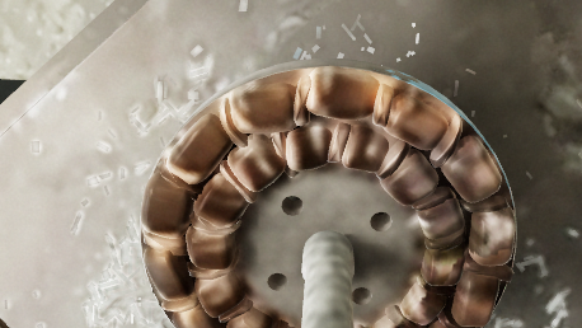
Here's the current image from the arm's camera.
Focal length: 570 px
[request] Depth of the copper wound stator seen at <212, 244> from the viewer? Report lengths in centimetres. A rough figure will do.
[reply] 20 centimetres.
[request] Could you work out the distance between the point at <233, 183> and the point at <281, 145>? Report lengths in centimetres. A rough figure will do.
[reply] 2 centimetres.
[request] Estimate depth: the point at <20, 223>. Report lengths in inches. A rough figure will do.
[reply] 11 inches.
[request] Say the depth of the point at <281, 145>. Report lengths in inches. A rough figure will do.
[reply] 8 inches.
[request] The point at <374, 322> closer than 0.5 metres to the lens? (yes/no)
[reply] Yes.
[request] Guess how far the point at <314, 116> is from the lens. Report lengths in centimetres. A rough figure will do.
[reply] 19 centimetres.
